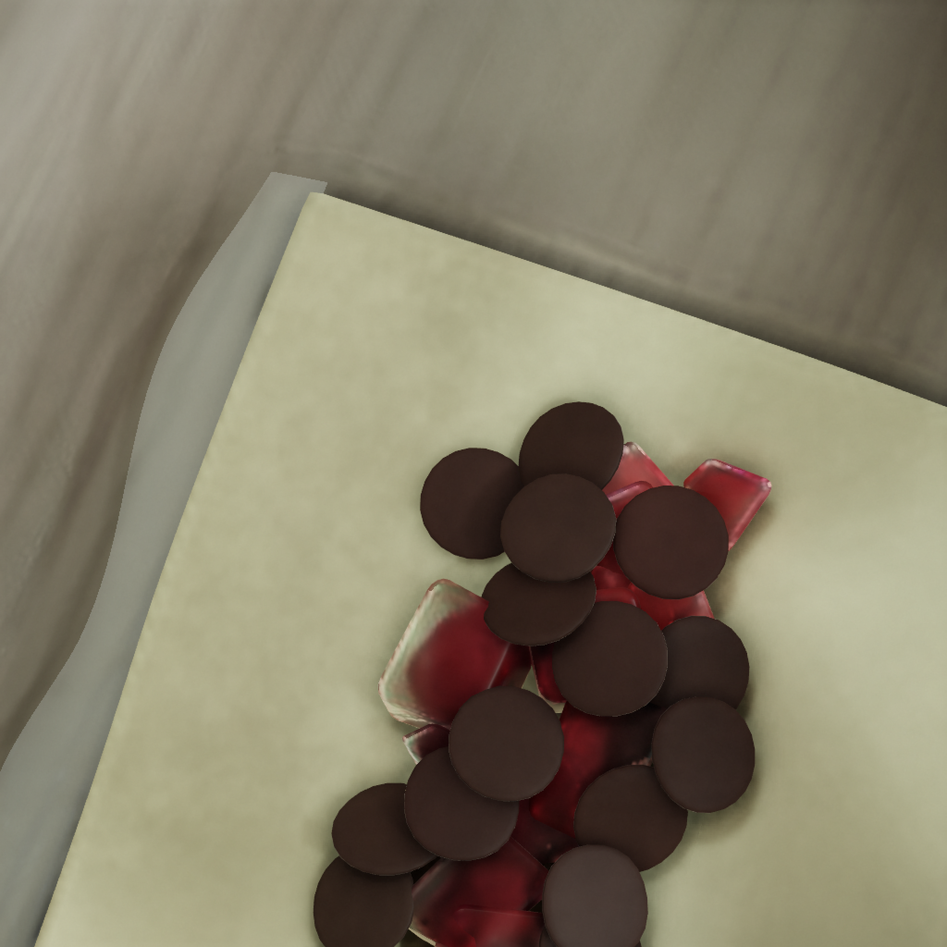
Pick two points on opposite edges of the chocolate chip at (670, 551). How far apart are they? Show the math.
Actual size ≈ 2.2 cm
Opposite edges: (670, 485), (670, 599)
Size in pixels = 599 - 485 = 114 px
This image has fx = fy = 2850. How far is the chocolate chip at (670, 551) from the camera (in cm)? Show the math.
Depth = focal length · actual size / size in pixels = 2850 · 2.2 / 114 = 55.0 cm
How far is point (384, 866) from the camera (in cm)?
53.3
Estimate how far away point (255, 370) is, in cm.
56.5
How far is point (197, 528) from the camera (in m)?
0.56
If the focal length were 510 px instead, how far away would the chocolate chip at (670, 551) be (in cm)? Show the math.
Depth = focal length · actual size / size in pixels = 510 · 2.2 / 114 = 9.8 cm
